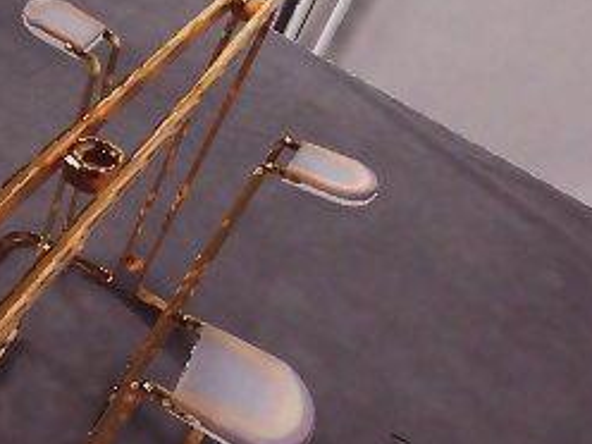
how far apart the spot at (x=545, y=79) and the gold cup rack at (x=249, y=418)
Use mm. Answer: 1218
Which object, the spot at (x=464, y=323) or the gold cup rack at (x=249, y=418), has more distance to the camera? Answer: spot at (x=464, y=323)
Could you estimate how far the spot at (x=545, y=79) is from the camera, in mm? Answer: 1198
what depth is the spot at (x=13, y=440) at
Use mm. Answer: 213
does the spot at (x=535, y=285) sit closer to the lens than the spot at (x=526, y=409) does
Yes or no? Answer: no
